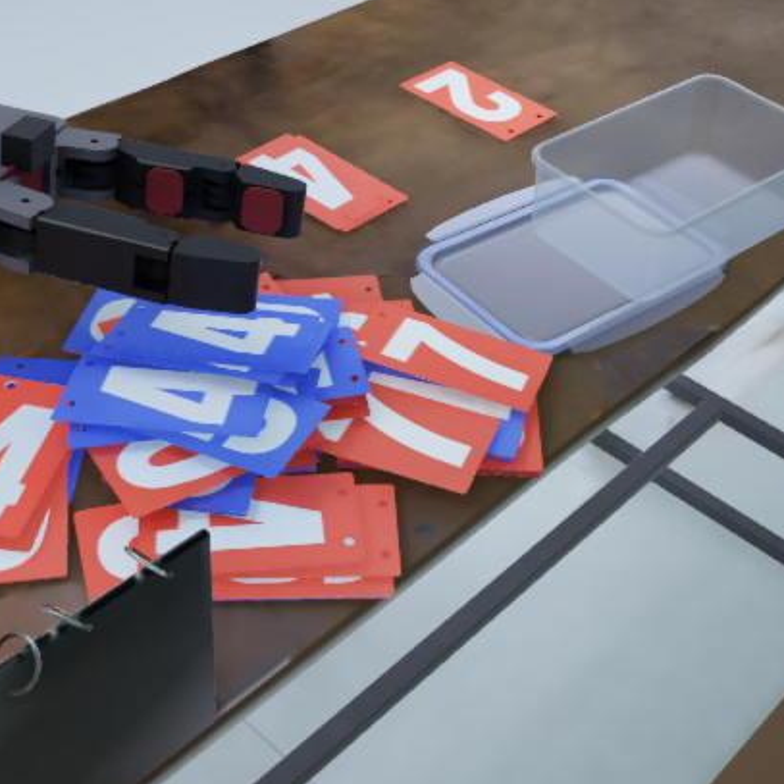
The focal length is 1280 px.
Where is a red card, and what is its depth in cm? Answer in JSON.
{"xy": [526, 366], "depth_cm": 94.4}
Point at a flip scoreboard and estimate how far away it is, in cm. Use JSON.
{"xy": [18, 765], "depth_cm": 58.9}
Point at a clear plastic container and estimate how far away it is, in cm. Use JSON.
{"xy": [725, 193], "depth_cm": 114.0}
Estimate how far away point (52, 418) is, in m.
0.849
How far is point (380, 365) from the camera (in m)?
0.935
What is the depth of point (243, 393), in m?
0.870
